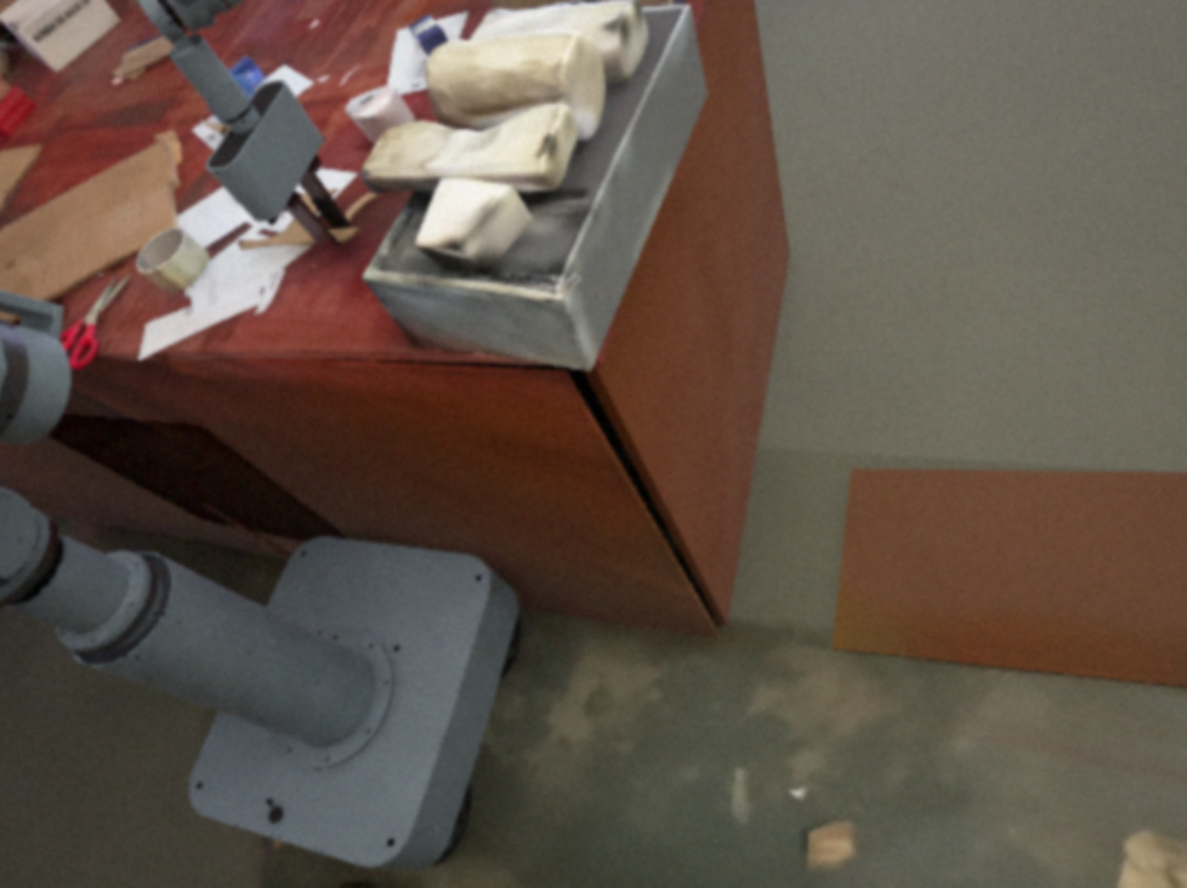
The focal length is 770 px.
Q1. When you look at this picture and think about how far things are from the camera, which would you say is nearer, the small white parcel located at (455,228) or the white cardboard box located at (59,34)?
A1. small white parcel

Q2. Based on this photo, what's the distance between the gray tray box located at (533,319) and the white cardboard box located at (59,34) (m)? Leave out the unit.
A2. 1.699

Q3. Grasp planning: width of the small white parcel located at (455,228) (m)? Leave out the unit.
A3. 0.093

